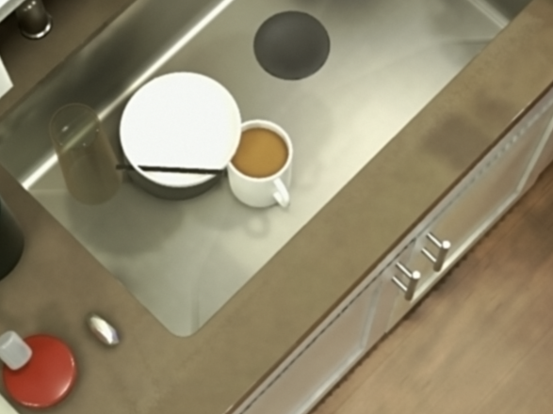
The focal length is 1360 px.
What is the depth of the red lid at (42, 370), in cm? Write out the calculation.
Real size ~ 8.7 cm
Opposite edges: (18, 401), (64, 343)
Size in the image = sqrt((64 - 18)**2 + (401 - 343)**2) = 74 px
Distance from the camera = focal length * real size / size in the image = 1360 * 8.7 / 74 = 159.9 cm
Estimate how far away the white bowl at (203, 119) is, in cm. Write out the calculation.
Real size ~ 16.3 cm
Opposite edges: (124, 111), (237, 147)
Size in the image = sqrt((237 - 124)**2 + (147 - 111)**2) = 119 px
Distance from the camera = focal length * real size / size in the image = 1360 * 16.3 / 119 = 186.3 cm
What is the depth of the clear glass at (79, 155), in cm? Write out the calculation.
Real size ~ 7.2 cm
Opposite edges: (59, 162), (110, 145)
Size in the image = sqrt((110 - 59)**2 + (162 - 145)**2) = 54 px
Distance from the camera = focal length * real size / size in the image = 1360 * 7.2 / 54 = 181.3 cm
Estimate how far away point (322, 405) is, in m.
2.514
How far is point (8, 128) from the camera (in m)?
1.815
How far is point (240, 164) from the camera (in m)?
1.839
